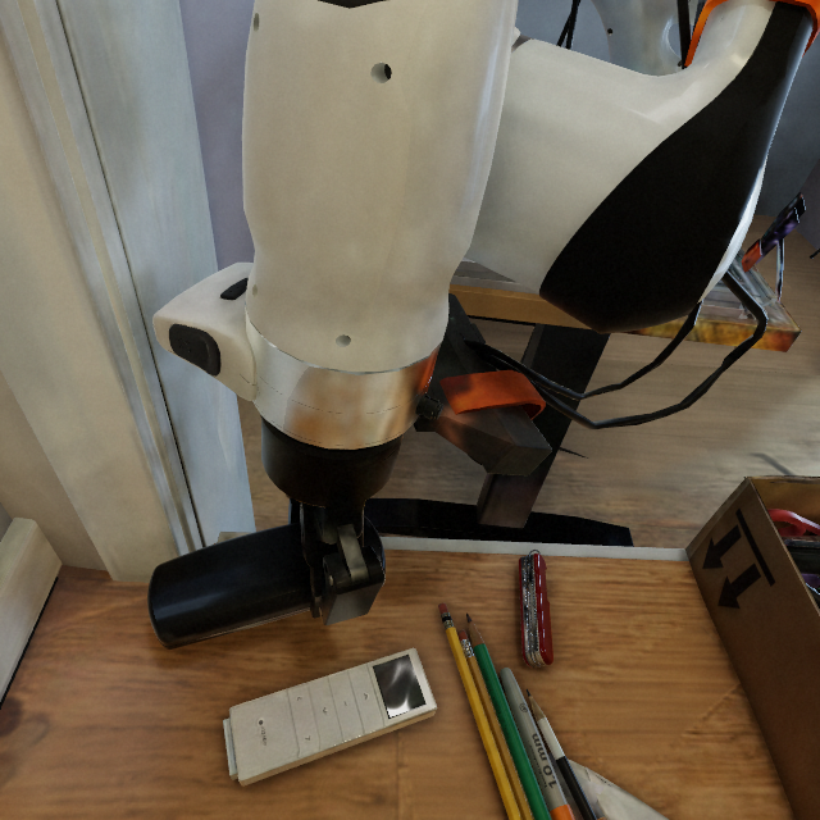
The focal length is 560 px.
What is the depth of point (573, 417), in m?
0.352
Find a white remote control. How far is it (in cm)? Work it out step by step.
Pixel: (364, 713)
Edges: (226, 750), (426, 676)
Size in the image = √((426 - 226)² + (750 - 676)²) = 213 px
Actual size ≈ 13.3 cm
Distance from the camera = focal length · actual size / size in the image = 560 · 13.3 / 213 = 35.0 cm
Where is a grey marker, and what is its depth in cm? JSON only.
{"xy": [545, 765], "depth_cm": 35.9}
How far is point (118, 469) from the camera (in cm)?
33.1
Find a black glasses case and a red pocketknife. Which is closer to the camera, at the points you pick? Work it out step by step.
Black glasses case: at (210, 575), depth ≈ 36.5 cm
Red pocketknife: at (534, 610), depth ≈ 42.4 cm
Comparison: 36.5 < 42.4
Closer: black glasses case
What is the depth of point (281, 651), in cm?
40.5
